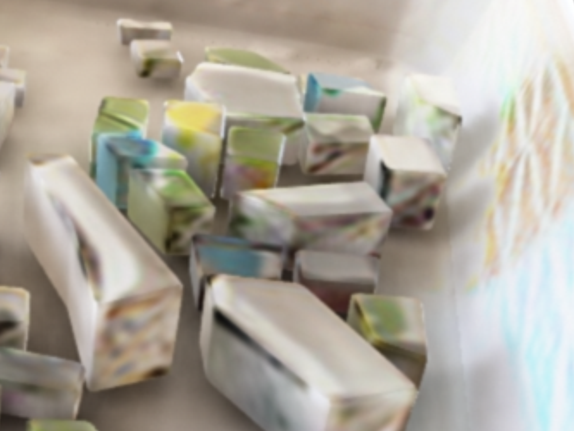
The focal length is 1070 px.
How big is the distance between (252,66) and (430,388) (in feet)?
0.27

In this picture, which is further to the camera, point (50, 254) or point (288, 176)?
point (288, 176)

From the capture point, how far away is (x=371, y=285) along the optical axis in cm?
14.0

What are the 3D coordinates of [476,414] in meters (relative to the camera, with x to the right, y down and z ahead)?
(0.022, 0.023, 0.128)

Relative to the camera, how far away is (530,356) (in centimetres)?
12.8

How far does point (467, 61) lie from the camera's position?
0.704 feet

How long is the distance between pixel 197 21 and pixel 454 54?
0.06 meters

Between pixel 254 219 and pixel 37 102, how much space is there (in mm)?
59

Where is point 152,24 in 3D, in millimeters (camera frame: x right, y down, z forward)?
(-27, -38, 210)

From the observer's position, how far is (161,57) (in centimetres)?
19.6

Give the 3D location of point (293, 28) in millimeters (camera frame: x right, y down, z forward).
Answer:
(1, -41, 232)

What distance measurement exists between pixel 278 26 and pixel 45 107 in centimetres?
6.6

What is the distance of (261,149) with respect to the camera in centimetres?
16.2

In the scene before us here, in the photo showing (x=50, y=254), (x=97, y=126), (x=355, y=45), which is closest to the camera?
(x=50, y=254)

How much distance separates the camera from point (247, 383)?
4.73 inches

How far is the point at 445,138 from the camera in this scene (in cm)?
17.7

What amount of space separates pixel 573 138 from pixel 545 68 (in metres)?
0.03

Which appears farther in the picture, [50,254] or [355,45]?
[355,45]

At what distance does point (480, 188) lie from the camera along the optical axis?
0.557 feet

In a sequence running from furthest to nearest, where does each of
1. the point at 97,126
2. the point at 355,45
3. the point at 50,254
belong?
the point at 355,45
the point at 97,126
the point at 50,254

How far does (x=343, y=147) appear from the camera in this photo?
0.17 meters

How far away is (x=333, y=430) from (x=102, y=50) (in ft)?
0.39
